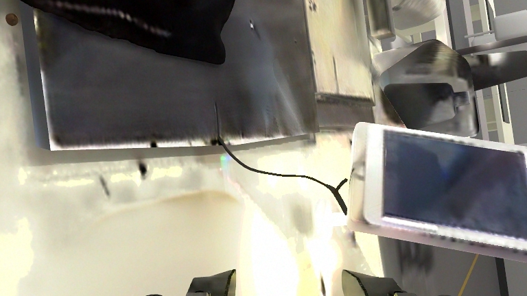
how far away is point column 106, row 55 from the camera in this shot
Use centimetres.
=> About 41.7 centimeters
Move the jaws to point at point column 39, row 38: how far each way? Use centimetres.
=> Left 15.5 centimeters; up 11.5 centimeters
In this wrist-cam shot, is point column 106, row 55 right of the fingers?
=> No
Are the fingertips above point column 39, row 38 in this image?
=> No
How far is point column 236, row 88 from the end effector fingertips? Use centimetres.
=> About 37.8 centimeters
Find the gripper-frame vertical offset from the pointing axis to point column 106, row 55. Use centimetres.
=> Up 11.0 centimeters
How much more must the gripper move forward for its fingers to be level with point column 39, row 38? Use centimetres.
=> About 14.1 centimeters
